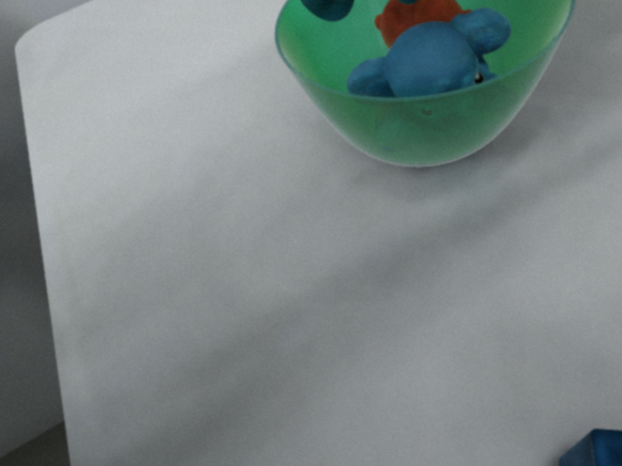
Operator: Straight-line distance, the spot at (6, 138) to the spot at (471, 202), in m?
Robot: ~0.584 meters
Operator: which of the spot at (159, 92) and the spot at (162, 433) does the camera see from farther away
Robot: The spot at (159, 92) sits farther back.
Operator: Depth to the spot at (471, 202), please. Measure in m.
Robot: The spot at (471, 202) sits about 0.252 meters away.
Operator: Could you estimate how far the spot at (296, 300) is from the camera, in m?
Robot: The camera is 0.246 meters from the spot at (296, 300).
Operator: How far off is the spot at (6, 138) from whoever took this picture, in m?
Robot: Roughly 0.592 meters from the viewpoint.
